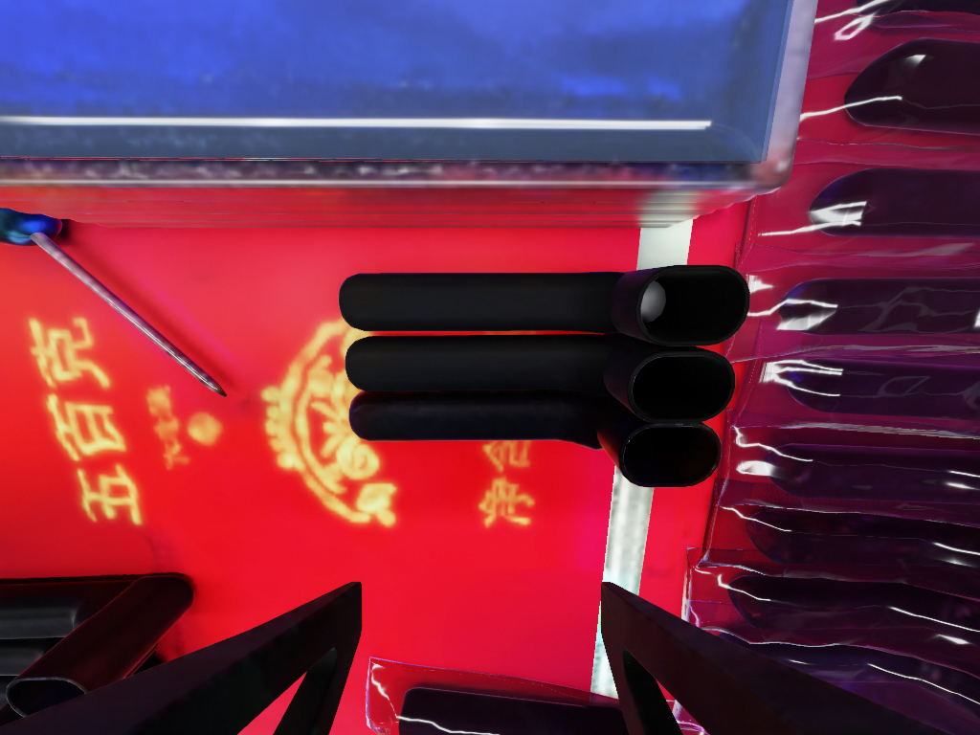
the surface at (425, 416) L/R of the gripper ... left
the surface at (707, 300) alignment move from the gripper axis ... 7.6 cm to the right; 8.5 cm up
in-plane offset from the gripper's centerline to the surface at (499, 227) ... 0.6 cm to the right; 11.9 cm up
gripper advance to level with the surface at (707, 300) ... 2.5 cm
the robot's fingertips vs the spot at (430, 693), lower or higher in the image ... higher
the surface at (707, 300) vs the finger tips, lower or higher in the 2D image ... higher
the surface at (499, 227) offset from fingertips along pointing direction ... 4.7 cm
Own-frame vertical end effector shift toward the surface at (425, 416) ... up
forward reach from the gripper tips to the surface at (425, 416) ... 4.8 cm
